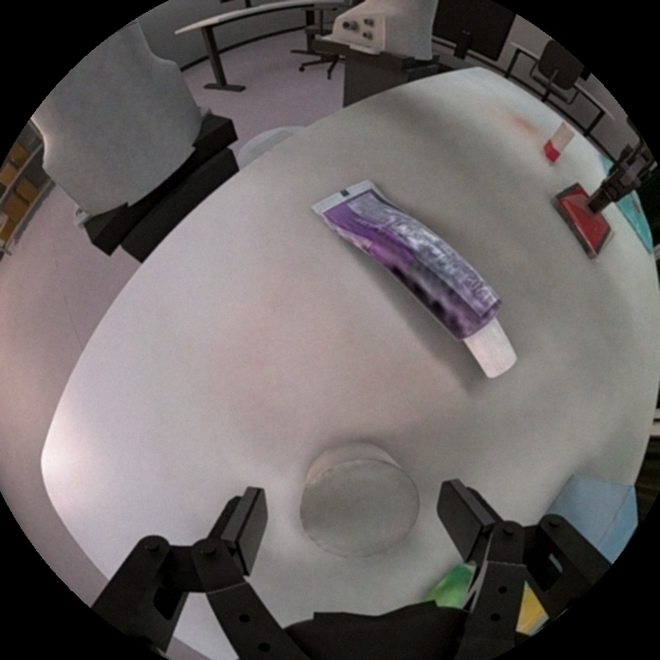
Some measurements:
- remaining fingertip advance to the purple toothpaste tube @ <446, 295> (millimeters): 24
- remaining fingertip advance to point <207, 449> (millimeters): 30
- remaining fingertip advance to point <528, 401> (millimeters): 37
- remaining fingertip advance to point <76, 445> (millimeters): 23
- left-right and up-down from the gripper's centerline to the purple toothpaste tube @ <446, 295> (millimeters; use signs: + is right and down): 50, -97
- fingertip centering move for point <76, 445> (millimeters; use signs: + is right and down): -229, 21
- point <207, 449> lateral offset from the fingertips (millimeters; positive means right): -86
